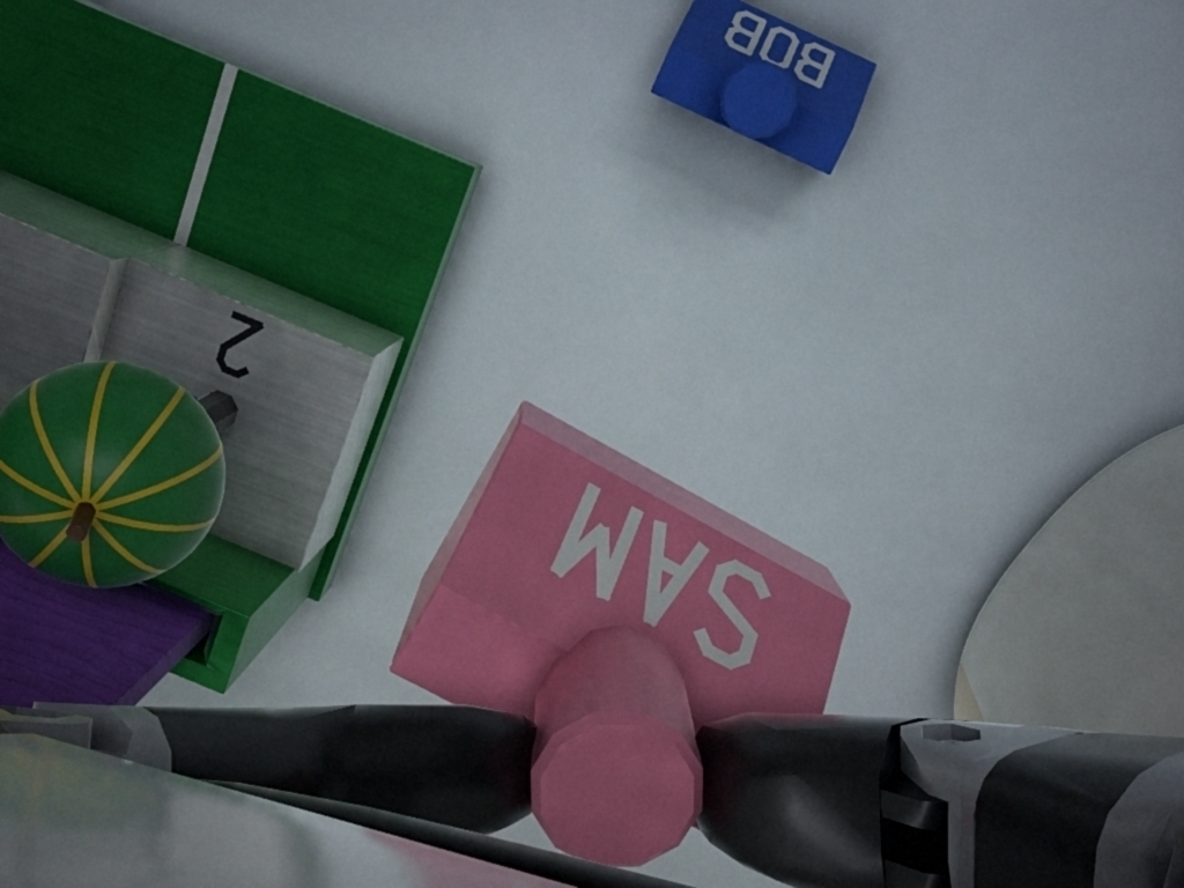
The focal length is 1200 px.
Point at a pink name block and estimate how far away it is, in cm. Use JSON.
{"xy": [524, 606], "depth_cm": 11.2}
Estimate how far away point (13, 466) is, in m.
0.194
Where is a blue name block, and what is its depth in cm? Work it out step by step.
Location: (771, 103)
Edge pixels: (675, 37), (856, 121)
Apparent size = sqrt((856 - 675)^2 + (121 - 37)^2) = 200 px
Physical size ≈ 4.0 cm
Distance from the camera = focal length * physical size / apparent size = 1200 * 4.0 / 200 = 24.0 cm
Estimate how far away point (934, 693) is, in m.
0.297
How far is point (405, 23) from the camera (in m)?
0.268
